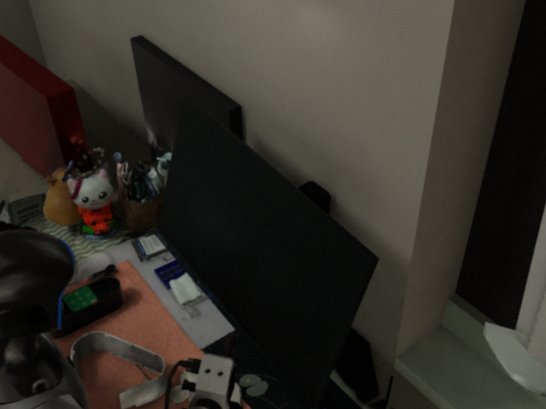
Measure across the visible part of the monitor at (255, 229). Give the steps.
Physical size ≈ 62.3 cm
Endpoints: (175, 135), (374, 370)
Size in the image = √((374 − 175)² + (370 − 135)²) = 308 px
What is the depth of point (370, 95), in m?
1.03
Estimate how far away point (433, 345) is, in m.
1.34
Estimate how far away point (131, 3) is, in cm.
158.5
